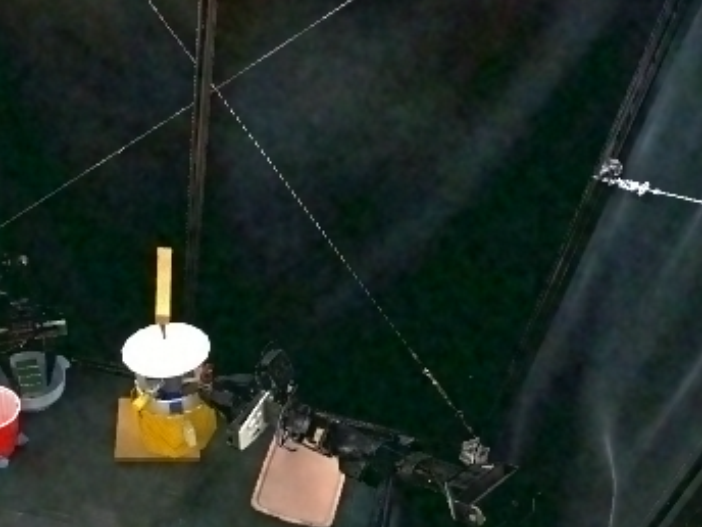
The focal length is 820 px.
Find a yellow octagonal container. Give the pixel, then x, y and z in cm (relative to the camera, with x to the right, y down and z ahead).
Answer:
(196, 434), at (-24.8, 27.5, 129.3)

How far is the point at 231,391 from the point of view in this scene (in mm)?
1257

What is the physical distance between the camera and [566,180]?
124.8 centimetres

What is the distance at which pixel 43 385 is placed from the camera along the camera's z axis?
5.067ft

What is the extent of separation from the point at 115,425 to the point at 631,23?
3.576ft

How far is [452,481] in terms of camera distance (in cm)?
99.0

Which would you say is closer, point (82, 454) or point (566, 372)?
point (566, 372)

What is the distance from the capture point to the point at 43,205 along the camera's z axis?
1420 mm

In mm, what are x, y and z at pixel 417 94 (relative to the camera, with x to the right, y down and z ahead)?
(96, -239, 1206)

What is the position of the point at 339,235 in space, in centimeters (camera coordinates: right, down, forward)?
(-1.8, -4.3, 136.6)

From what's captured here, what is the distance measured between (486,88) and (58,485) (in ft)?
3.141

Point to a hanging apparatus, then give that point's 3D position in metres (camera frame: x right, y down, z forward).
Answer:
(176,354), at (-0.263, 0.138, 1.224)

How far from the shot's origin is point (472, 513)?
93.2 cm

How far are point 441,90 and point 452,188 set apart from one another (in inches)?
6.26

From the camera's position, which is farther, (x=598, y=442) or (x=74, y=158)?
(x=74, y=158)

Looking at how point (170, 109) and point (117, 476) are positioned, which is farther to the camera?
point (117, 476)

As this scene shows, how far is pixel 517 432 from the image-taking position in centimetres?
136.6

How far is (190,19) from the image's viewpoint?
1.193 metres

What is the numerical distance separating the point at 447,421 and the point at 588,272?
520 mm
